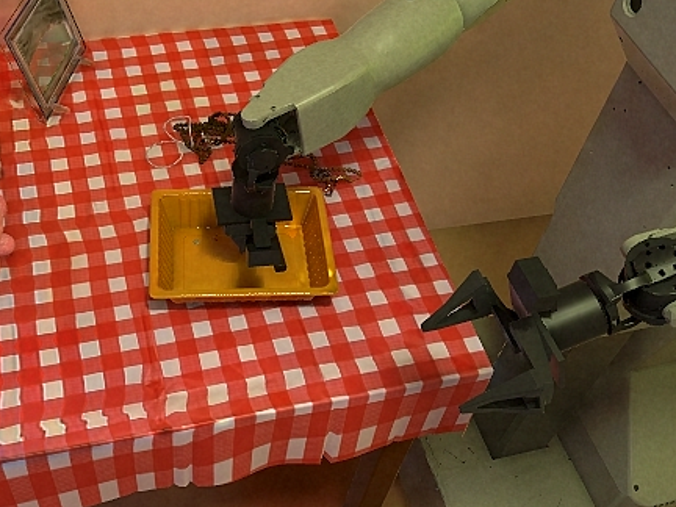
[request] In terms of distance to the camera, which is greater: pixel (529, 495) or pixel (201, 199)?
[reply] Pixel (529, 495)
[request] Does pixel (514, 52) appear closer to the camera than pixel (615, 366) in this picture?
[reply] No
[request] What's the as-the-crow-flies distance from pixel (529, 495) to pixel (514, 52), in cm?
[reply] 93 centimeters
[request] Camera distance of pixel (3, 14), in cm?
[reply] 144 centimeters
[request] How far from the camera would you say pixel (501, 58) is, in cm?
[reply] 188 centimeters
